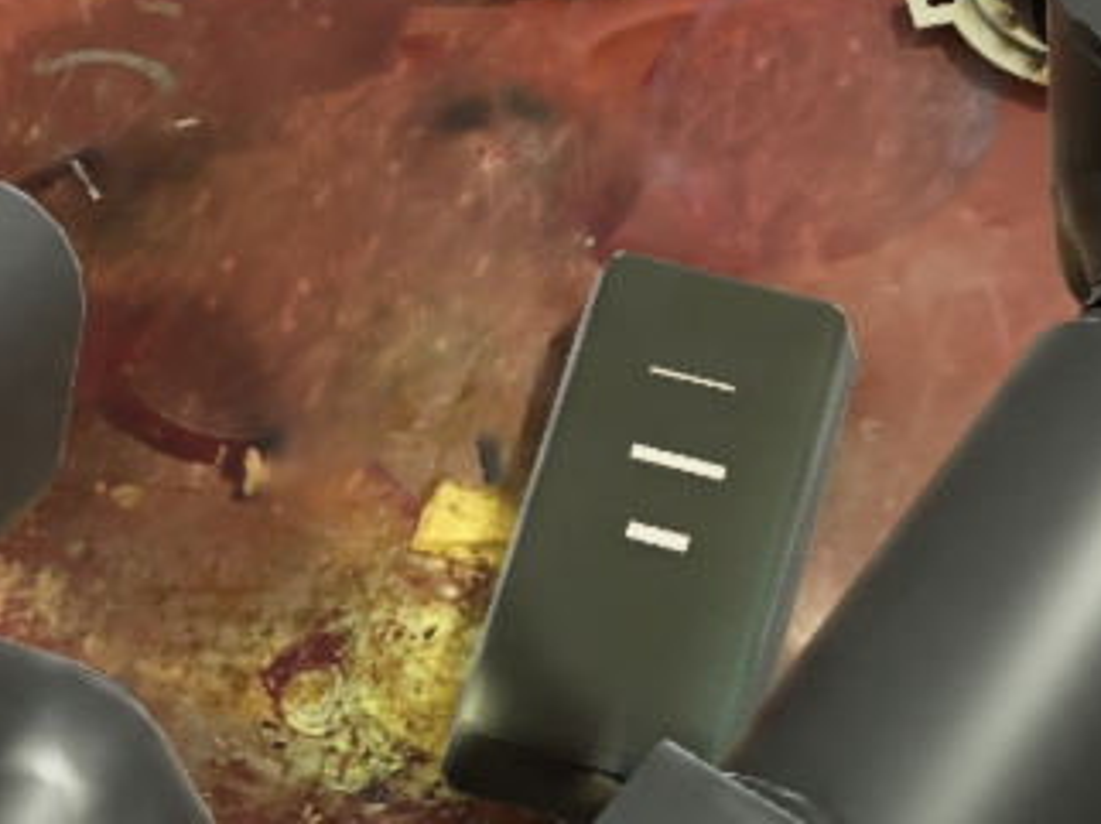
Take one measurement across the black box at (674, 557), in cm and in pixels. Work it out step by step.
Physical size ≈ 10.8 cm
Edge pixels: (520, 508), (796, 596)
Apparent size = √((796 - 520)² + (596 - 508)²) = 290 px
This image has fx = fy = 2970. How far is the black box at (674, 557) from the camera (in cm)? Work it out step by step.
Depth = focal length × physical size / apparent size = 2970 × 10.8 / 290 = 110.6 cm
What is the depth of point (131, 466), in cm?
117.5
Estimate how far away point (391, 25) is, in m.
1.285
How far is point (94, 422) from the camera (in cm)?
118.6
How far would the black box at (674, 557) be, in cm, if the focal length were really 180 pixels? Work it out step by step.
Depth = focal length × physical size / apparent size = 180 × 10.8 / 290 = 6.7 cm
